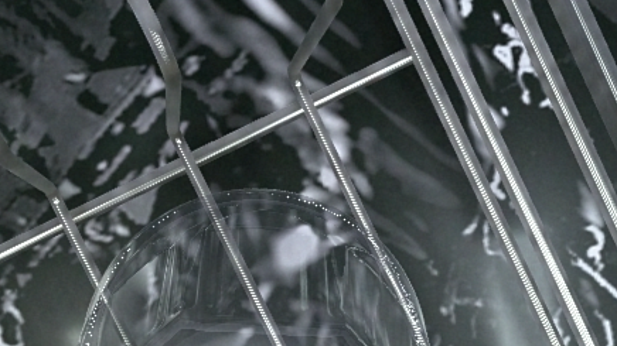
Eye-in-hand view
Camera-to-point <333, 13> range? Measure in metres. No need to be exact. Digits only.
0.18
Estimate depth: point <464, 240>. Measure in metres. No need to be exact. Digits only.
0.28
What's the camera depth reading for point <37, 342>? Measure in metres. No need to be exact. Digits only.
0.27
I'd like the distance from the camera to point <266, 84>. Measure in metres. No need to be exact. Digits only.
0.27
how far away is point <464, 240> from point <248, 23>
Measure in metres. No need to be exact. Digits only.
0.08
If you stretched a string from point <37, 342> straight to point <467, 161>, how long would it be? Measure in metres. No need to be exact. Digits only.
0.12
